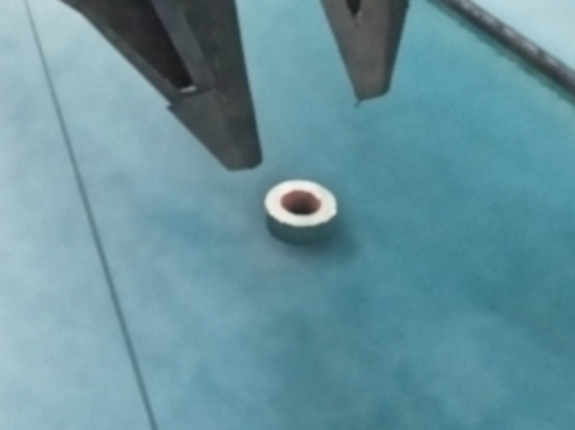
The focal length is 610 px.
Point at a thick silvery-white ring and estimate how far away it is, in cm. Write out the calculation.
Location: (288, 223)
Endpoints: (266, 214), (333, 214)
Apparent span = 333 - 266 = 67 px
Real span ≈ 2.4 cm
Depth = focal length · real span / apparent span = 610 · 2.4 / 67 = 21.9 cm
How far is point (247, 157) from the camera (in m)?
0.167
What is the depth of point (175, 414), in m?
0.172
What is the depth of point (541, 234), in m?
0.226
